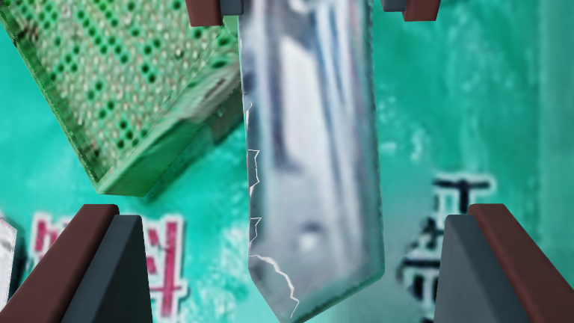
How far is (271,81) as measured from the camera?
8.9 cm

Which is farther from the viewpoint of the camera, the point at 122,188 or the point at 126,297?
the point at 122,188

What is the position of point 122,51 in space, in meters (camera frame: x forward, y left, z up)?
(0.221, 0.057, 0.038)

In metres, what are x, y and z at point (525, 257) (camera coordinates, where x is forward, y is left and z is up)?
(0.065, -0.024, -0.010)

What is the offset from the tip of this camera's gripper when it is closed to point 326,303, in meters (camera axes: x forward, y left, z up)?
(0.005, -0.004, -0.004)

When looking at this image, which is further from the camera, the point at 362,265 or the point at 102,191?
the point at 102,191

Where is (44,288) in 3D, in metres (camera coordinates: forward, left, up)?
(0.060, 0.023, -0.012)

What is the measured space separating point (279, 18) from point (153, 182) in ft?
0.49

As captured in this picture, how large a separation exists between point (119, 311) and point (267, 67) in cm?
4.0

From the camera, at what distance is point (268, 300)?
3.41 inches

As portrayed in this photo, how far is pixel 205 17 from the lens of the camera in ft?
0.28

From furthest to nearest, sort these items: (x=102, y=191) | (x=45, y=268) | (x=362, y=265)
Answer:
(x=102, y=191) → (x=362, y=265) → (x=45, y=268)

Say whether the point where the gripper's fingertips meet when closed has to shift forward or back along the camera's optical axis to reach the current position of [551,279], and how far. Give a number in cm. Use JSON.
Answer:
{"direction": "back", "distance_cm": 1.8}

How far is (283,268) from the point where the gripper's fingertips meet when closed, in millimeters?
6

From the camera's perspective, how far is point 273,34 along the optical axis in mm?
91

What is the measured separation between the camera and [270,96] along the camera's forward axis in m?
0.09

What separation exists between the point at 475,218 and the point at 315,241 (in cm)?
2.2

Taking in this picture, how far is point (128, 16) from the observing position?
222mm

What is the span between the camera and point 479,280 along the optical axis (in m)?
0.06

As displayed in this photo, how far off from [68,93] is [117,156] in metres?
0.03

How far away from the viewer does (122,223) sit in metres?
0.07

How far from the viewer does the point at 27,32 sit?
241 millimetres

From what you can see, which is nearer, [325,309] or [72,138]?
[325,309]

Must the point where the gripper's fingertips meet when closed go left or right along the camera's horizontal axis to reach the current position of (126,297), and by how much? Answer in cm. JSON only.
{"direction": "left", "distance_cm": 1.8}

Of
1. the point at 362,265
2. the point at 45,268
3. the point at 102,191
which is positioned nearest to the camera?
the point at 45,268
